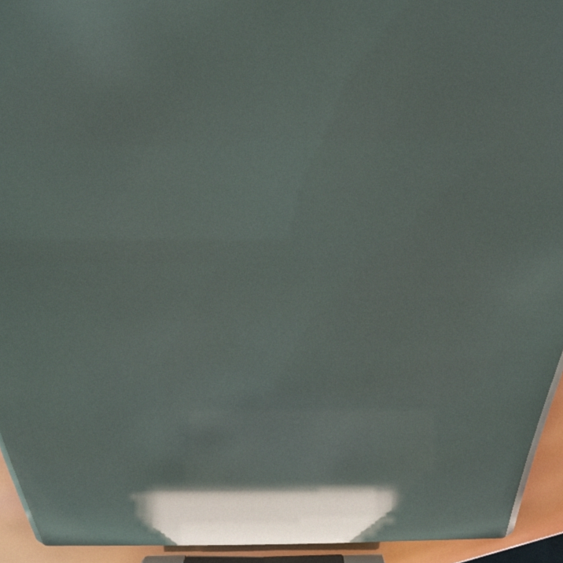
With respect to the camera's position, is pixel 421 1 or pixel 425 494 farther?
pixel 425 494

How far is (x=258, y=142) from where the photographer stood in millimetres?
42

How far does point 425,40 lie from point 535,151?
0.010 metres

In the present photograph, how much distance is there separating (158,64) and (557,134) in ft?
0.079

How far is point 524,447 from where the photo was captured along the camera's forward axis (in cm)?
6.1

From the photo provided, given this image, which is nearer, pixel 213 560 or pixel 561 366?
pixel 561 366

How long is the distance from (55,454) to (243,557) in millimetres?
31

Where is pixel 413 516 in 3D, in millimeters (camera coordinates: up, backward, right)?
(-23, -67, 13)

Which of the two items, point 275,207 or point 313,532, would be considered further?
point 313,532

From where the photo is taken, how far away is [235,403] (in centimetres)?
5.7

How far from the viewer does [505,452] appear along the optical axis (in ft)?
0.200

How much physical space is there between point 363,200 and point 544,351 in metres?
0.020

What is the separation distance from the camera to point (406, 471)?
6.3 cm

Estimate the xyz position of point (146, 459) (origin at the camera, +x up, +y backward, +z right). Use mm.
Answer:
(-16, -62, -12)

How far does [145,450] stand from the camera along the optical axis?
61mm

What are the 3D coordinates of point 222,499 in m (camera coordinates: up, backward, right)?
(-0.021, -0.066, -0.006)

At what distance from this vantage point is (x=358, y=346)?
53 mm

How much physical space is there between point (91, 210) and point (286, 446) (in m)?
0.028

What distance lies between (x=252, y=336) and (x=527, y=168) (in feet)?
0.075

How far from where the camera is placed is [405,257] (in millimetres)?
47

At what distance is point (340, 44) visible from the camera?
0.038m
